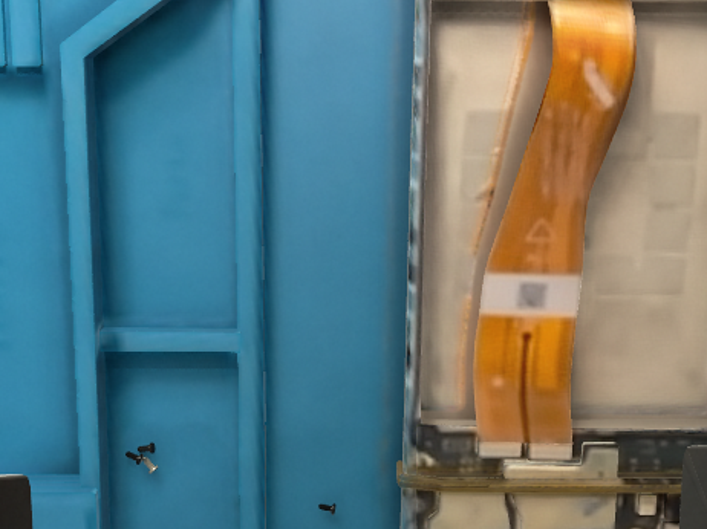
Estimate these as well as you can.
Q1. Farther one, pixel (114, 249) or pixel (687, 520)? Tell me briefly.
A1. Pixel (114, 249) is further.

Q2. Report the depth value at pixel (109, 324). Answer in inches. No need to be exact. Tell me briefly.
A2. About 9 inches.

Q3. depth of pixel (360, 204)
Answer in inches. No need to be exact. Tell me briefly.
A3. Its depth is about 9 inches.

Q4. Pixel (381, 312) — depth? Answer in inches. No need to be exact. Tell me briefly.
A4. Looks like 9 inches.

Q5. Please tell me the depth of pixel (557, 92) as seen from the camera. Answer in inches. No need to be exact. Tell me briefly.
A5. Roughly 8 inches from the viewpoint.

